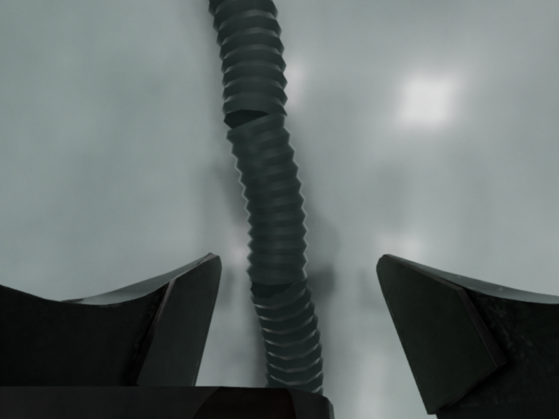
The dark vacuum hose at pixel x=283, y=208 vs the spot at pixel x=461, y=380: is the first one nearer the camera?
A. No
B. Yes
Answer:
A
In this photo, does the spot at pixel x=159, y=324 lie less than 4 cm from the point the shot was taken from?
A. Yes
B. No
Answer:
B
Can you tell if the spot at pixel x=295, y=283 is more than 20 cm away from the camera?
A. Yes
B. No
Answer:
B
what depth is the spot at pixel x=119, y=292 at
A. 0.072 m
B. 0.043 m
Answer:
A
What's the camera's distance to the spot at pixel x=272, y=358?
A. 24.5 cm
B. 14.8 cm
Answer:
B
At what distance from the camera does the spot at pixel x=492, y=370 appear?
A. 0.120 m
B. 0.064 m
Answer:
B
